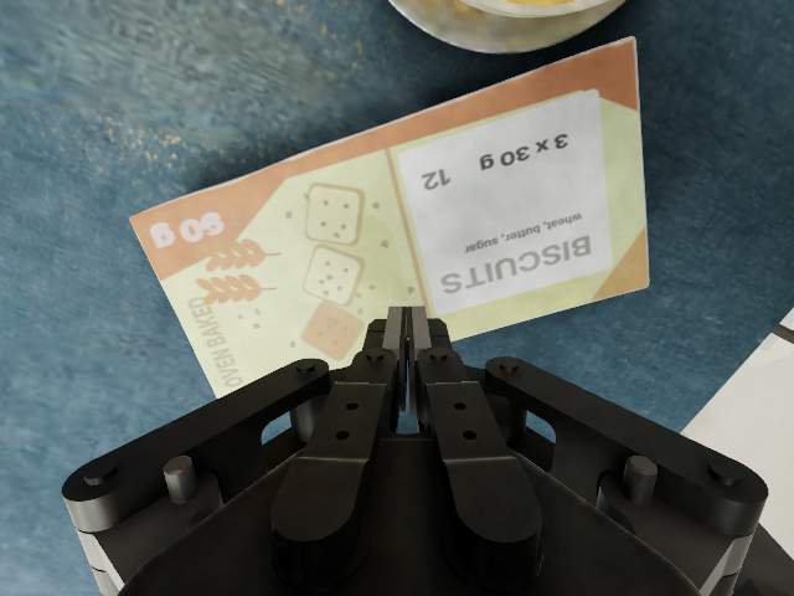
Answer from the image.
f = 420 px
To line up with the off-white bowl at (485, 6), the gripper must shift right.
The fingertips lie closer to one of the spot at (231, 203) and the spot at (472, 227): the spot at (472, 227).
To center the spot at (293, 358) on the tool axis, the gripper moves 53 mm left and 26 mm down.
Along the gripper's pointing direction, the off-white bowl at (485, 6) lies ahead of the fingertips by 18 mm.
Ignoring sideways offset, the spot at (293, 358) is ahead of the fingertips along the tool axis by 30 mm.
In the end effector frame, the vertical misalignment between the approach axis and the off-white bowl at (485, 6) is 108 mm up.
